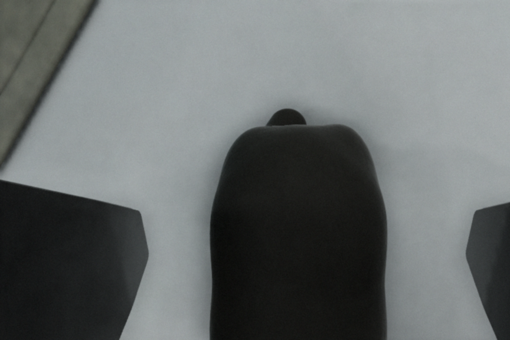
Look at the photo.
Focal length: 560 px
- How far away along the pointing direction is the point at (100,38) from the gripper fingertips? Report lengths in cm. No need to be exact.
- ~5 cm.
- Is the target, the point at (188,166), left or right of where the fingers are?
- Left.
- What is the distance between the camera and the point at (188,166)? Report lengths in cm. No need to be exact.
- ~13 cm.
- Operator check: the point at (100,38) left or right of TCP?
- Left.
